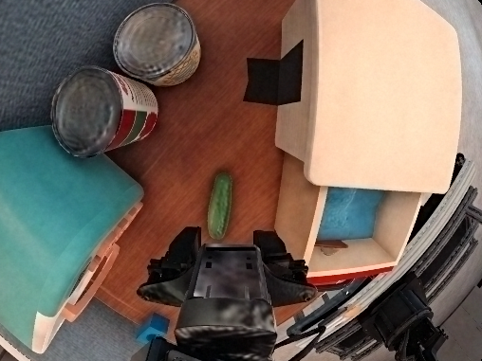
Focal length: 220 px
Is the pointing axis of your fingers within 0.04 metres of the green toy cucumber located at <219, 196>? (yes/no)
Yes
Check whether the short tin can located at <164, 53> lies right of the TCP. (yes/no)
No
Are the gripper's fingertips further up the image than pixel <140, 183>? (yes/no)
No
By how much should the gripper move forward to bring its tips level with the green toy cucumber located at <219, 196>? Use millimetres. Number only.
44
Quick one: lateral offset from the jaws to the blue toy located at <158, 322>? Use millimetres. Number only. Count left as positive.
100
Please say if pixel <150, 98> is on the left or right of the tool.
left
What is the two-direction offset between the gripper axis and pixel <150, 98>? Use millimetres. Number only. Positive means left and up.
(67, 108)
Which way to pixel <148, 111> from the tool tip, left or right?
left
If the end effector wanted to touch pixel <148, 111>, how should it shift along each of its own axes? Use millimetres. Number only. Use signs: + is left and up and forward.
(65, 96, 33)
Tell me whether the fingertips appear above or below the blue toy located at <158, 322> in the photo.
Above
